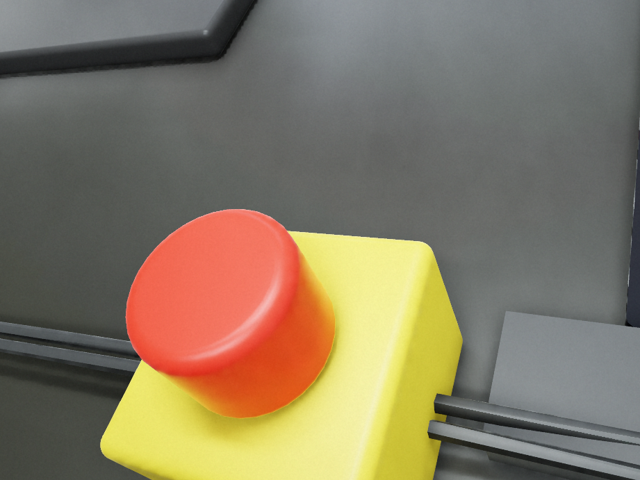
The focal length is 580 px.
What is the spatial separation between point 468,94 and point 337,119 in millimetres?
59

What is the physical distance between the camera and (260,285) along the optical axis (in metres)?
0.114

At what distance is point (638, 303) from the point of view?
16.1cm

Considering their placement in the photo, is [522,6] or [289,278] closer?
[289,278]

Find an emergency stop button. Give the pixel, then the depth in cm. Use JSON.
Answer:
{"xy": [212, 387], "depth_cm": 11.5}

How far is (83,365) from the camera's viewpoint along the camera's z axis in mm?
204

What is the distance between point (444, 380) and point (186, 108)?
21.9 centimetres

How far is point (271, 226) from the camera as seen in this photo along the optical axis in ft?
0.402

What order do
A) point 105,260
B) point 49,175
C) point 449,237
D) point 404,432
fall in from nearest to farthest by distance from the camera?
1. point 404,432
2. point 449,237
3. point 105,260
4. point 49,175

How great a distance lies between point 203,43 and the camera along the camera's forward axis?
32.9 cm

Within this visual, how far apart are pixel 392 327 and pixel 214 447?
48 millimetres

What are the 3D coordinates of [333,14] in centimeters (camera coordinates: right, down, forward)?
(0.8, -12.5, 32.3)

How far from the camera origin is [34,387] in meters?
0.236

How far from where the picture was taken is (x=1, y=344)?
0.222 metres

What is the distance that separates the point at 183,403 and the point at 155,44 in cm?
26.3

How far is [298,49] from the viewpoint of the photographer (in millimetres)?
314

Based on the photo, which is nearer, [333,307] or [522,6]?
[333,307]

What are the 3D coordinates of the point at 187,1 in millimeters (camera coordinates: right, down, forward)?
(-80, -145, 352)
